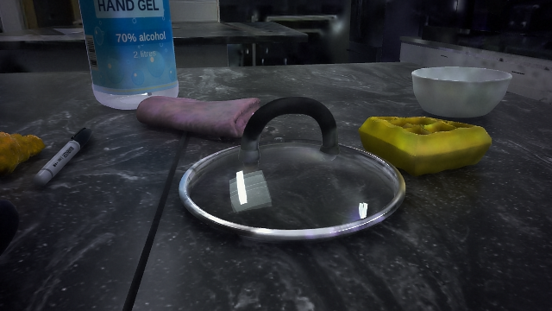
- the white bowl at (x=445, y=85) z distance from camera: 474 mm
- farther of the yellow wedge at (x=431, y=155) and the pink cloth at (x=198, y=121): the pink cloth
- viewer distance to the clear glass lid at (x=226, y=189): 269 mm
